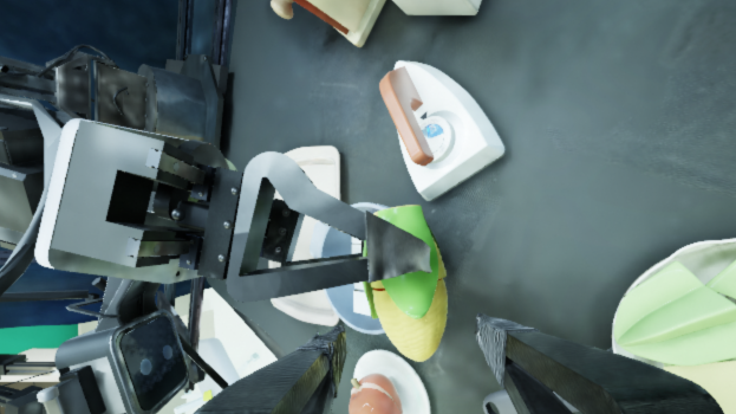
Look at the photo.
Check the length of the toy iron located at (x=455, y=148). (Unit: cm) 12.3
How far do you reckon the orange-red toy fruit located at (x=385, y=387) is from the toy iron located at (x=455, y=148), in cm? 22.9
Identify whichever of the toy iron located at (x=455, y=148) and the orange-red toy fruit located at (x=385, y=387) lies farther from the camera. orange-red toy fruit
